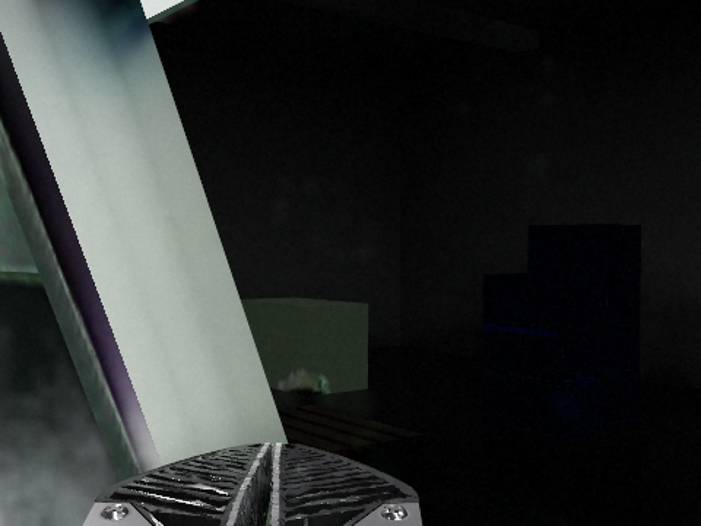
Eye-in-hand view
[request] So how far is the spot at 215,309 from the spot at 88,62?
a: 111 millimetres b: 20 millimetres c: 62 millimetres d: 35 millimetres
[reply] c
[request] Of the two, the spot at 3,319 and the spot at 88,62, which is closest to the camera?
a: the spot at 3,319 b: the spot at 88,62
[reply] b
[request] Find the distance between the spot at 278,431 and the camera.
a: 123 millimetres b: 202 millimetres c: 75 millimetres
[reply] b
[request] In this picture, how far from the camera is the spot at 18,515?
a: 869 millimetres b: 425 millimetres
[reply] b
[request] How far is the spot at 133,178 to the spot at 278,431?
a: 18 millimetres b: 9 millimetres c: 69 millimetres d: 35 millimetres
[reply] c
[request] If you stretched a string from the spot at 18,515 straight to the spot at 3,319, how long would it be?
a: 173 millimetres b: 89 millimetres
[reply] a
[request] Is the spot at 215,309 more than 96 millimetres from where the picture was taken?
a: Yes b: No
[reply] a
